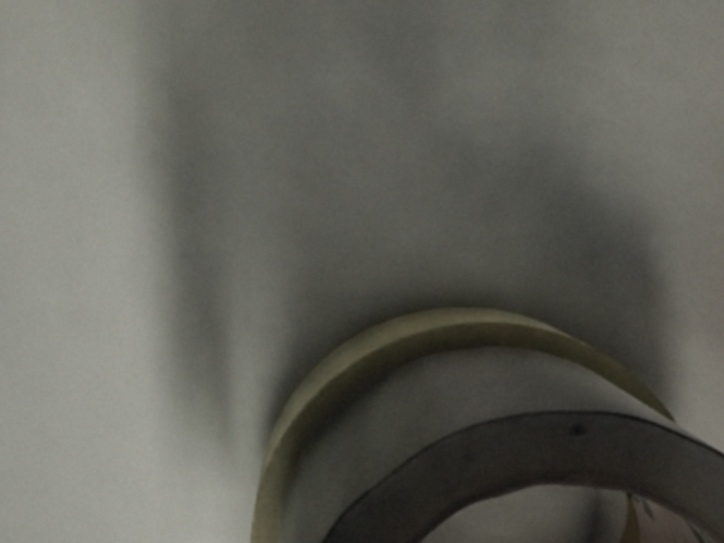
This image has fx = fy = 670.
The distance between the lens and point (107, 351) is 7.3 inches.
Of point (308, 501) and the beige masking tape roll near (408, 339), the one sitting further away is the beige masking tape roll near (408, 339).
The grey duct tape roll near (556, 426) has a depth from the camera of 4.8 inches.
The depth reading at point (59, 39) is 6.9 inches.
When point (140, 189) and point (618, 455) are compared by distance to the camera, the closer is point (618, 455).
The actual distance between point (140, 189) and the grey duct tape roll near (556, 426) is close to 4.8 inches.
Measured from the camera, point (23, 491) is 7.4 inches away.
